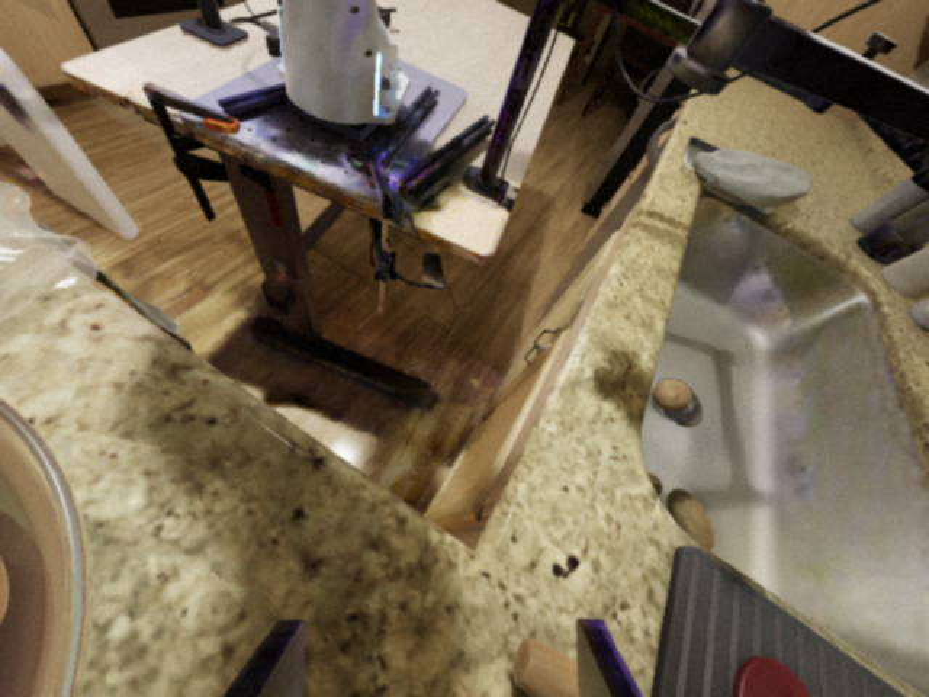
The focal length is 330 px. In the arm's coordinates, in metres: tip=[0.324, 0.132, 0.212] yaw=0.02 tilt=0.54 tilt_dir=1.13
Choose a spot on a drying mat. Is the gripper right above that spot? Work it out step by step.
Drying mat: pixel (701, 643)
Spot straight below the gripper: (401, 581)
Error right in the picture ≈ 0.223 m
Error up in the picture ≈ -0.042 m
Picture right, in the arm's axes = (cos(yaw), sin(yaw)) = (cos(0.02), sin(0.02)) = (1.000, 0.020)
Picture up, in the arm's axes = (-sin(yaw), cos(yaw)) = (-0.020, 1.000)
Move = error right × picture right + error up × picture up = 0.223 × (1.000, 0.020) + (-0.042) × (-0.020, 1.000) = (0.224, -0.038) m
Goal = tip + move = (0.324, 0.132) + (0.224, -0.038) = (0.548, 0.094) m
Length of the move = √(0.224² + (-0.038)²) = 0.227 m
Lined up (within 0.02 m)? 0.227 ≥ 0.02, so no
